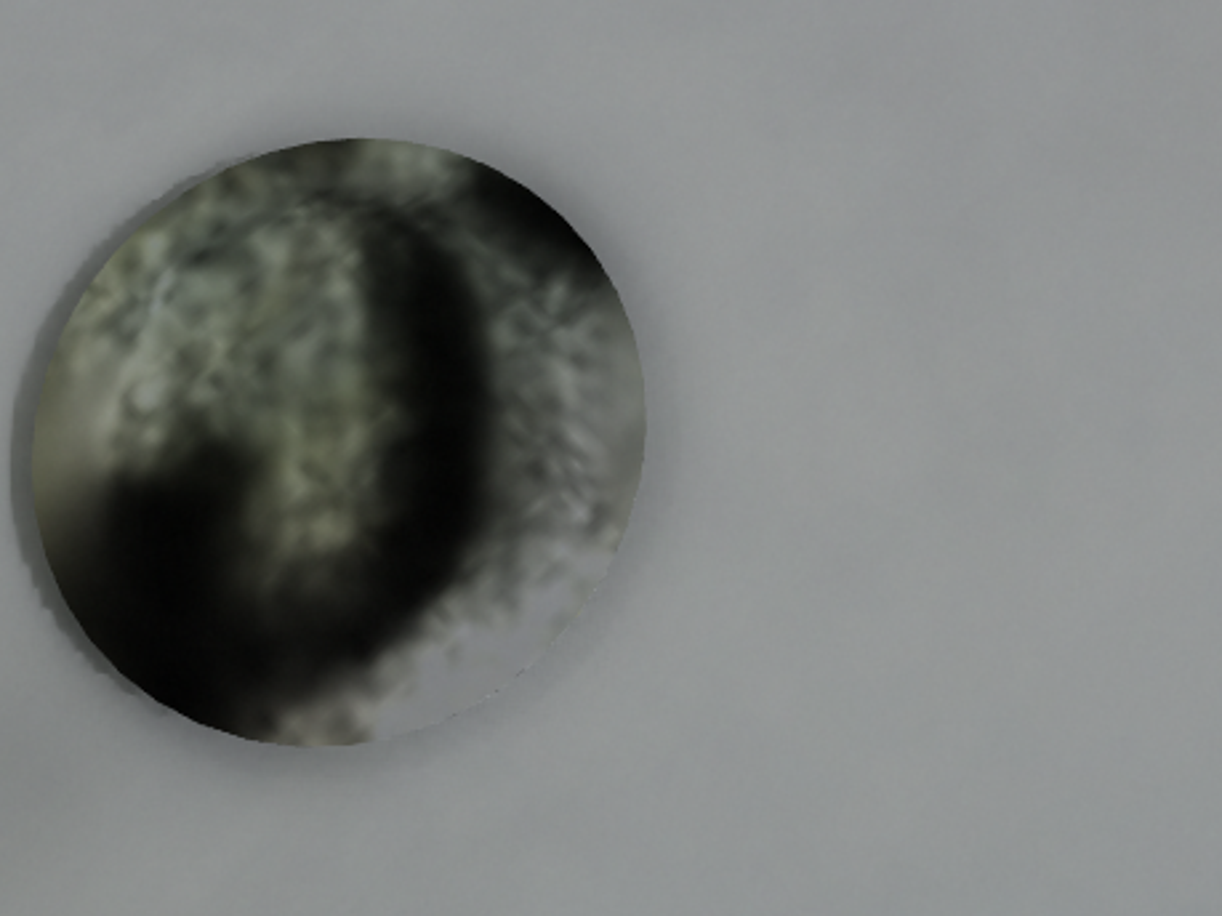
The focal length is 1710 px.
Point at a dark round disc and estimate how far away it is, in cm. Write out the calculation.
Pixel: (360, 368)
Endpoints: (114, 666), (564, 217)
Apparent size = √((564 − 114)² + (666 − 217)²) = 636 px
True size ≈ 5.6 cm
Depth = focal length × true size / apparent size = 1710 × 5.6 / 636 = 15.1 cm
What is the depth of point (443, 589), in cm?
14.3
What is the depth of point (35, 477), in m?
0.16
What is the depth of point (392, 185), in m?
0.16
